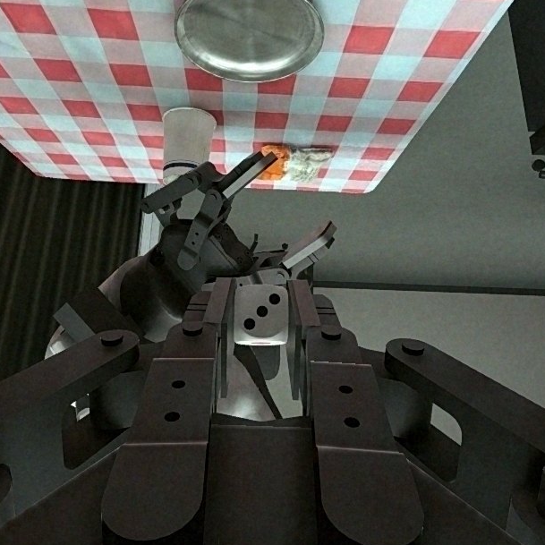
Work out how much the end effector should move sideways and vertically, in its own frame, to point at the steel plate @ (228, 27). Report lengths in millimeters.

Go 32 mm left and 142 mm up.

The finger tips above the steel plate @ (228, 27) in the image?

No.

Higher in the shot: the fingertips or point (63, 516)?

The fingertips are higher in the shot.

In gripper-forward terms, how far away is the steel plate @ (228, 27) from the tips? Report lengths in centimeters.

It's 32.1 cm.

